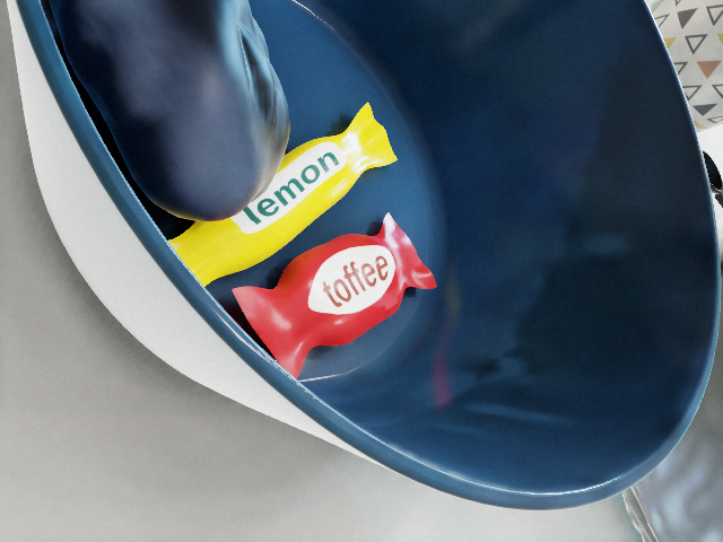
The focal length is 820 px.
Prompt: The red sweet located at (287, 317) — depth? Round it.
Response: Around 7 inches

Prompt: Which is nearest the camera out of the spot at pixel (391, 127) and the spot at pixel (638, 358)?
Response: The spot at pixel (638, 358)

Prompt: Figure out whether the spot at pixel (471, 24) or the spot at pixel (350, 289) is nearer the camera.
Response: The spot at pixel (350, 289)

Prompt: The spot at pixel (560, 154) and the spot at pixel (194, 248): which of them is farther from the lens?
Response: The spot at pixel (560, 154)

Prompt: Not the pixel distance, the real one: how far is the red sweet located at (287, 317) from the spot at pixel (638, 358)? Round it.
Response: Around 3 inches

